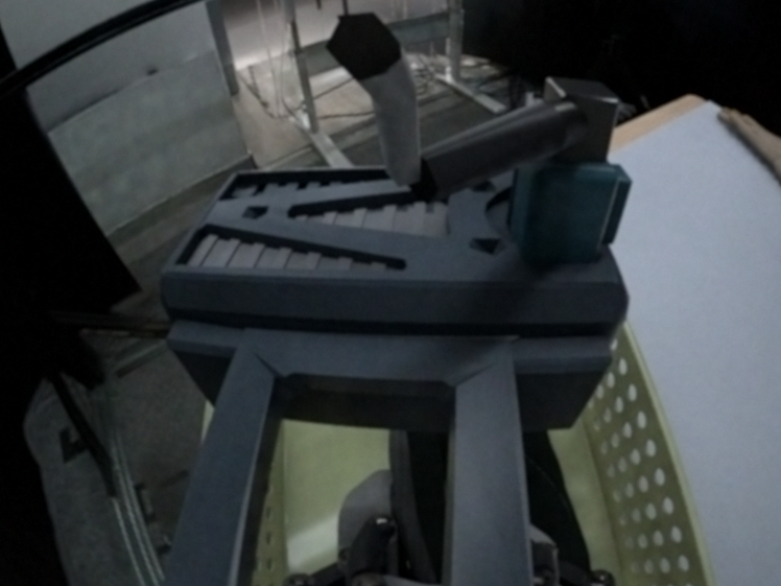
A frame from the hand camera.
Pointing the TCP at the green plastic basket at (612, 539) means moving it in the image down.
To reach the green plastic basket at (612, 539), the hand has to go right.
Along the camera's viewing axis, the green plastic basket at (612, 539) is 0.175 m out.
